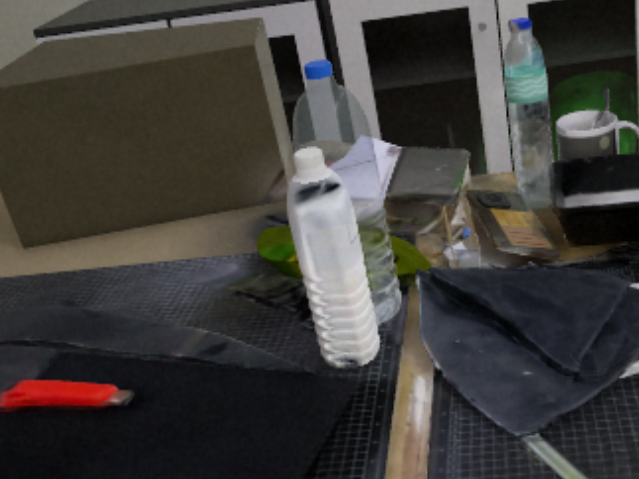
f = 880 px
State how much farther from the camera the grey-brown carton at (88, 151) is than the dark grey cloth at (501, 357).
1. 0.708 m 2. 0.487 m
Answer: 2. 0.487 m
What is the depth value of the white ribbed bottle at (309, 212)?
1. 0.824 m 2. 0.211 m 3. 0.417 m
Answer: 1. 0.824 m
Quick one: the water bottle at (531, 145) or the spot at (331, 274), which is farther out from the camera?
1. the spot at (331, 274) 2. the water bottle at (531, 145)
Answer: 2. the water bottle at (531, 145)
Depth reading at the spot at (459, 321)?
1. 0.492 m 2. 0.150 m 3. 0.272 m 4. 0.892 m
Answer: 4. 0.892 m
